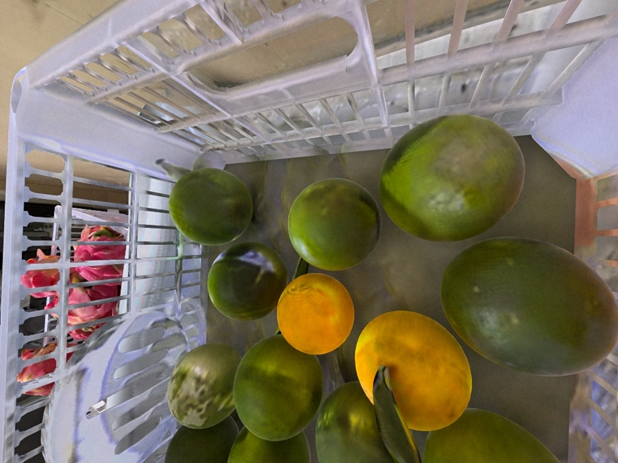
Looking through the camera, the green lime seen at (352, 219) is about twelve centimetres away.
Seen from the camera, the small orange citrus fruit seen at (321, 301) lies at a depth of fourteen centimetres.
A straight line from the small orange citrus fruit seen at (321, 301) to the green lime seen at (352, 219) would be five centimetres long.
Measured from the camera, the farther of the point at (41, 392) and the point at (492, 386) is the point at (41, 392).
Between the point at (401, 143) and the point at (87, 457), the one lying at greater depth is the point at (87, 457).
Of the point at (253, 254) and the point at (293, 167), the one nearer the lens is the point at (253, 254).
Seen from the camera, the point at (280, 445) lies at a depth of fifteen centimetres.
